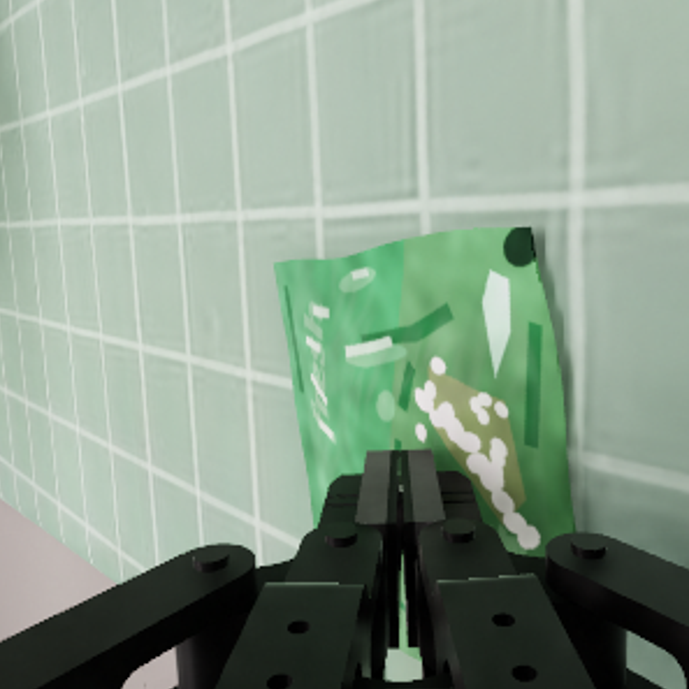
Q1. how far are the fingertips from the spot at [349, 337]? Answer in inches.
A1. 1.8 inches, roughly.

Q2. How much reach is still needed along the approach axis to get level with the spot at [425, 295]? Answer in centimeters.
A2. The spot at [425, 295]: 1.6 centimeters.

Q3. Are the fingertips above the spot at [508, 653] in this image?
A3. Yes.

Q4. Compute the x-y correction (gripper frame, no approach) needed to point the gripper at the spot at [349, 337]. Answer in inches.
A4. The gripper should go 0.5 inches to the left and 1.1 inches up.

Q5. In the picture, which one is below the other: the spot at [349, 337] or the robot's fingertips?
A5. In the picture, the robot's fingertips are below the spot at [349, 337].

